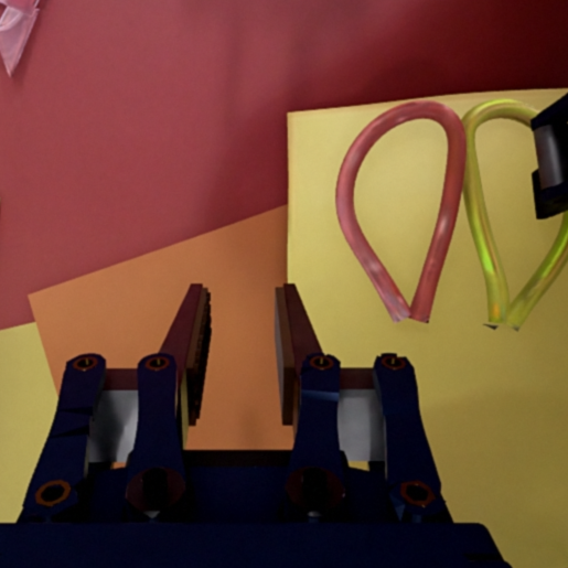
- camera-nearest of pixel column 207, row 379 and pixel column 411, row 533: Pixel column 411, row 533.
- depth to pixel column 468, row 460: 9.6 inches.
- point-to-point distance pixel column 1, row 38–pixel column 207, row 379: 8.1 inches.
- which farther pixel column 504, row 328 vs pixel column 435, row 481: Pixel column 504, row 328.
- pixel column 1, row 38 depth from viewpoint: 10.1 inches.
